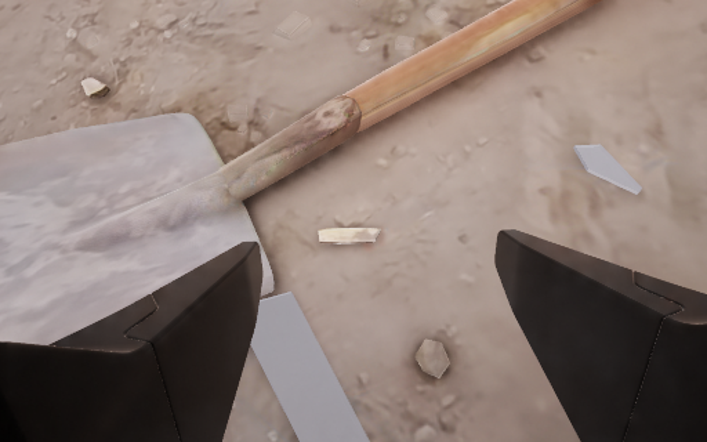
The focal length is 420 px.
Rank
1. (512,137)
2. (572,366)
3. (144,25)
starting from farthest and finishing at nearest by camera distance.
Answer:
(144,25) → (512,137) → (572,366)

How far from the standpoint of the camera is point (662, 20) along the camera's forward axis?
42.0 cm

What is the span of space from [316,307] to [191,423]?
293mm

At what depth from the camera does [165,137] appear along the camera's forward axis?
0.417 metres

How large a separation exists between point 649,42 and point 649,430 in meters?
0.476

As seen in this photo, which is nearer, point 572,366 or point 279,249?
point 572,366

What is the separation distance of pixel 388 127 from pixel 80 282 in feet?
0.979

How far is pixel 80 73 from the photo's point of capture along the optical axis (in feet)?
1.577

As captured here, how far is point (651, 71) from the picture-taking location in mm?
401

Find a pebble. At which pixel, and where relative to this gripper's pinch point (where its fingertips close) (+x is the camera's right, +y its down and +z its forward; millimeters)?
(431, 358), offset (54, 97, 212)

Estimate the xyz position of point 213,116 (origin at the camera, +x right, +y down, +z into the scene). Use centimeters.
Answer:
(-14.7, -11.0, 43.9)

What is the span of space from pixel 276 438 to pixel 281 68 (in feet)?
1.175

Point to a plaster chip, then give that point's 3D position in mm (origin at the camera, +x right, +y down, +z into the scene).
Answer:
[100,91], at (-277, -141, 456)

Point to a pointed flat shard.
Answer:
(604, 162)

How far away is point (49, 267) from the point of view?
0.335 metres

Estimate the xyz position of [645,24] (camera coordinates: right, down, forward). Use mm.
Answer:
(294, -198, 420)

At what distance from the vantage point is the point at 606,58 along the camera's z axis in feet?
1.350

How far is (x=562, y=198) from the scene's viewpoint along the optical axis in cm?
36.8

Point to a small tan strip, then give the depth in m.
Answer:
(325, 239), 0.374 m

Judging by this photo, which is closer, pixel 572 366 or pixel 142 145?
pixel 572 366

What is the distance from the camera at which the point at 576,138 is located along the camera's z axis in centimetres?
38.6
